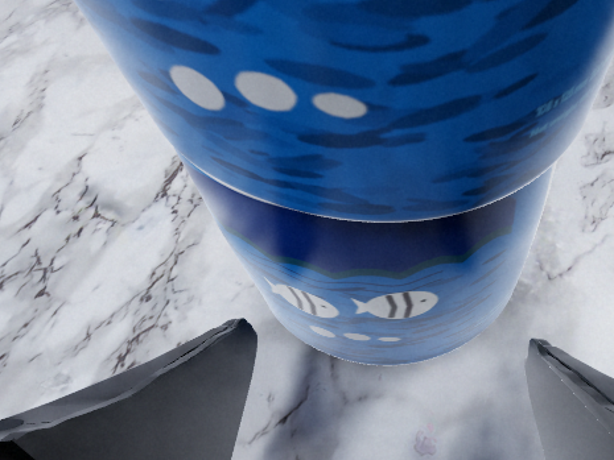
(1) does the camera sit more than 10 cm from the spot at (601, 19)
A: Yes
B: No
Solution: B: No
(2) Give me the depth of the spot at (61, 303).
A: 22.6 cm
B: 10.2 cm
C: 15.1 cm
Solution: A: 22.6 cm
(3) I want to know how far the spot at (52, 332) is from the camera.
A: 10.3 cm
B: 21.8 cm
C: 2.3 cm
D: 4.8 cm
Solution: B: 21.8 cm
